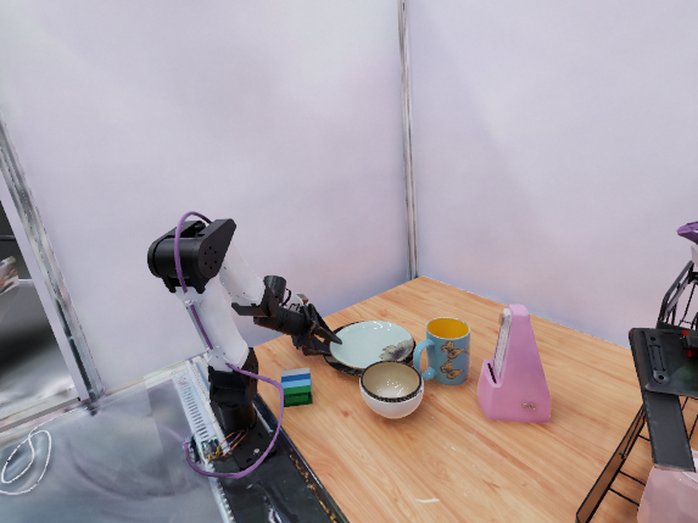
est. length of the pink metronome (centimetres):
20.8
the blue mug at x=452, y=341 measured width (centimetres):
11.1
the pink metronome measured width (centimetres):
10.8
the black dish rack at x=626, y=446 ↔ the pink metronome at x=518, y=365 distance (centimetres):
16.0
